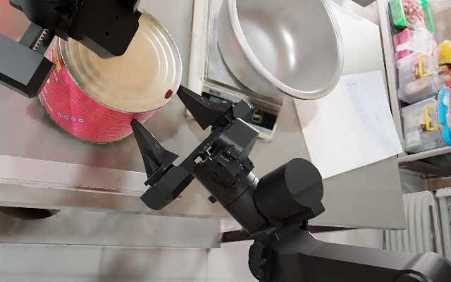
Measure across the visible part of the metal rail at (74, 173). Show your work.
Actual size ≈ 3.4 cm
Edges: (72, 190), (76, 164)
Size in the image = √((76 − 72)² + (190 − 164)²) = 26 px
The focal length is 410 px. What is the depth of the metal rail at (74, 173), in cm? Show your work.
Distance = focal length × actual size / size in the image = 410 × 3.4 / 26 = 53.6 cm
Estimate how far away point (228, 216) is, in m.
0.67
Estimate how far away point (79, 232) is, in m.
1.22
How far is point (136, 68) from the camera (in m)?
0.50
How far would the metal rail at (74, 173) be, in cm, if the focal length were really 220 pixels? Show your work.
Distance = focal length × actual size / size in the image = 220 × 3.4 / 26 = 28.8 cm
